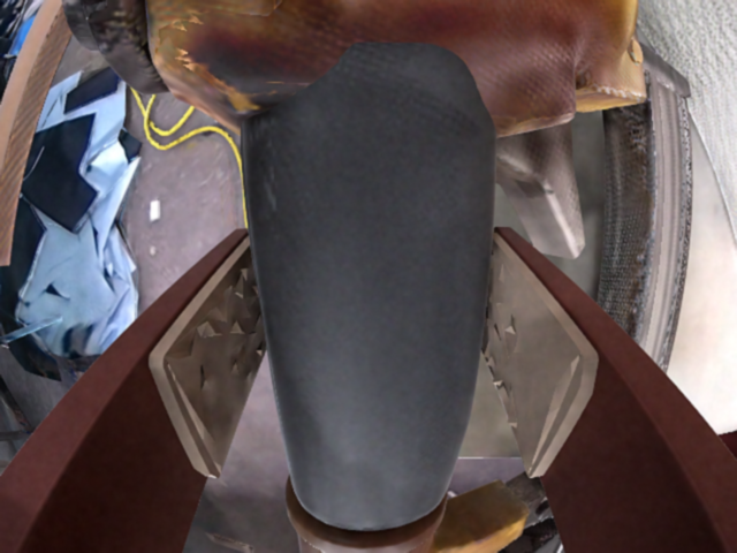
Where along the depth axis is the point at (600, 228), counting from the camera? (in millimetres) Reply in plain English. The distance between the lens and the point at (600, 228) is 121 millimetres.
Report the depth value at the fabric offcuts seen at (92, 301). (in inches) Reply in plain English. The fabric offcuts seen at (92, 301) lies at roughly 30.5 inches from the camera.
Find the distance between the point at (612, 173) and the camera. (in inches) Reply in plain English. The range from the camera to the point at (612, 173) is 3.5 inches.
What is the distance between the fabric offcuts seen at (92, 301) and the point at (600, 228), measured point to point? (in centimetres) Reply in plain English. The direct distance between the fabric offcuts seen at (92, 301) and the point at (600, 228) works out to 106.8 centimetres.
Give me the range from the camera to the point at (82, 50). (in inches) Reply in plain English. In camera coordinates, the point at (82, 50) has a depth of 31.8 inches.
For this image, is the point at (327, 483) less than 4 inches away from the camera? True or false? True.
